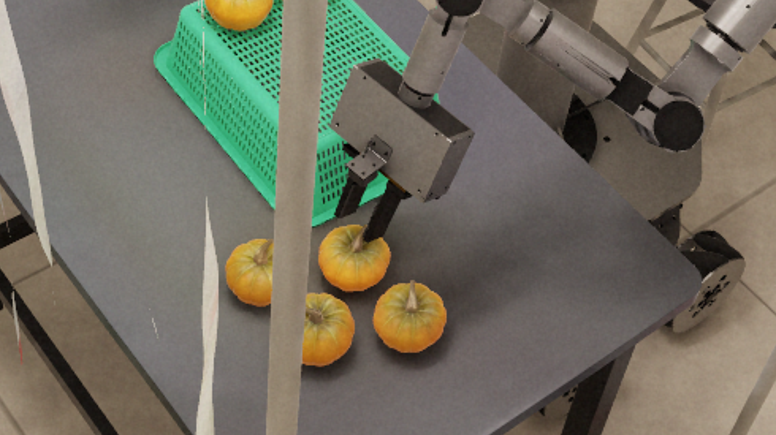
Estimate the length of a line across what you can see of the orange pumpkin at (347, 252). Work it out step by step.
True size ~ 7.8 cm
Edges: (329, 234), (378, 283)
Size in the image = sqrt((378 - 329)**2 + (283 - 234)**2) = 69 px
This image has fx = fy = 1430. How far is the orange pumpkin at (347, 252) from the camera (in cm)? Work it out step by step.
Distance = focal length * true size / size in the image = 1430 * 7.8 / 69 = 161.7 cm
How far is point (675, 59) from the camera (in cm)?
302.1
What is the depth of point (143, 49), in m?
1.84
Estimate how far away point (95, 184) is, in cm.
168.6
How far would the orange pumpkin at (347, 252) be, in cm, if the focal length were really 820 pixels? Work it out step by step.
Distance = focal length * true size / size in the image = 820 * 7.8 / 69 = 92.7 cm
